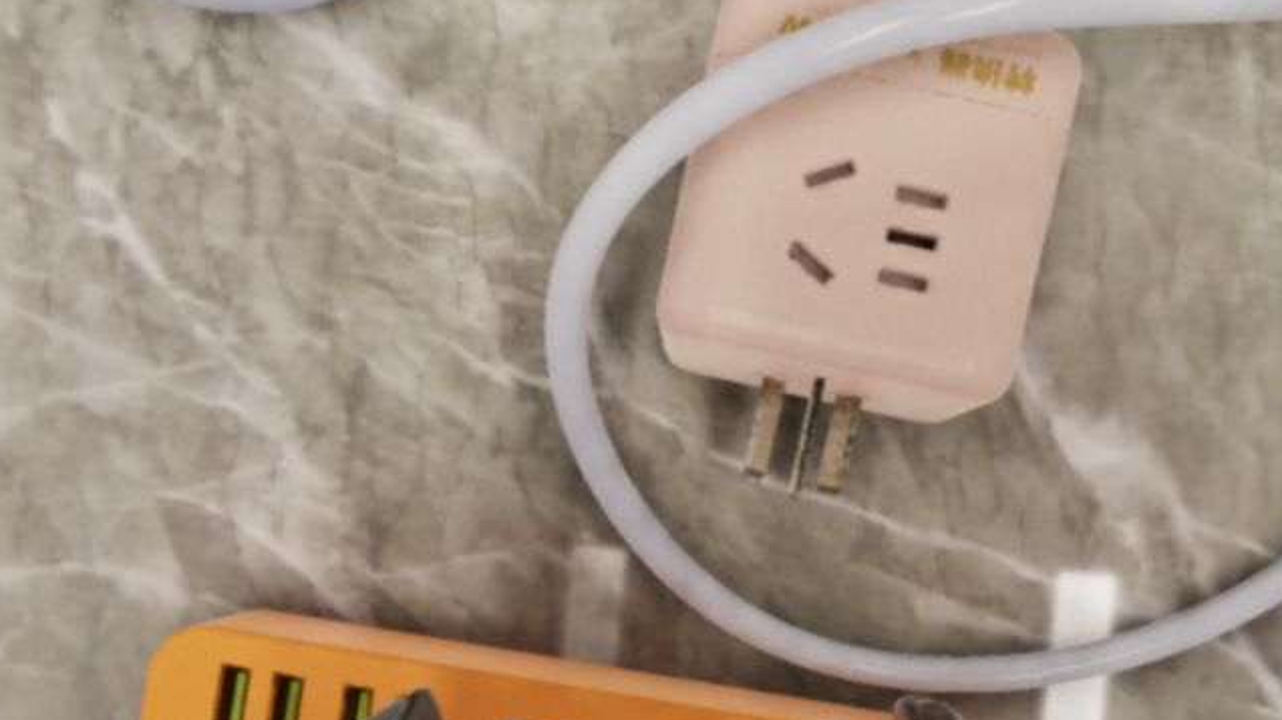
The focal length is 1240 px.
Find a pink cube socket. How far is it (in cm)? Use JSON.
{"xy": [872, 240], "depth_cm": 18.7}
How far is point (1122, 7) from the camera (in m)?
0.16
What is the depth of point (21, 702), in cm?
24.8
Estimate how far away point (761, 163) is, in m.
0.19
